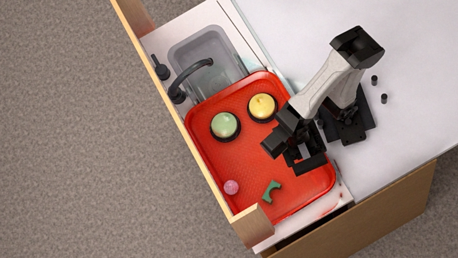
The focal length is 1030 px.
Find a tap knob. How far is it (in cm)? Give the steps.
Position in the image: (159, 70)
Edge pixels: (152, 54), (167, 79)
Size in pixels = sqrt((167 - 152)^2 + (79 - 54)^2) = 29 px
Actual size ≈ 8.5 cm
Distance from the camera = focal length * actual size / size in pixels = 1030 * 8.5 / 29 = 301.9 cm
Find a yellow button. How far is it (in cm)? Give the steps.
Position in the image: (258, 110)
Edge pixels: (246, 108), (278, 108)
Size in pixels = 278 - 246 = 32 px
Actual size ≈ 9.0 cm
Distance from the camera = focal length * actual size / size in pixels = 1030 * 9.0 / 32 = 289.7 cm
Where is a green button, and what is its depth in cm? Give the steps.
Position in the image: (226, 126)
Edge pixels: (209, 127), (241, 127)
Size in pixels = 241 - 209 = 32 px
Actual size ≈ 9.0 cm
Distance from the camera = focal length * actual size / size in pixels = 1030 * 9.0 / 32 = 289.7 cm
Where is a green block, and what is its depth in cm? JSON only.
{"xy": [273, 184], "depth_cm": 280.0}
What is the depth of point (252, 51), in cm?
295.5
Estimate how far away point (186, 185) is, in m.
3.639
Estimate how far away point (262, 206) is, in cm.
281.8
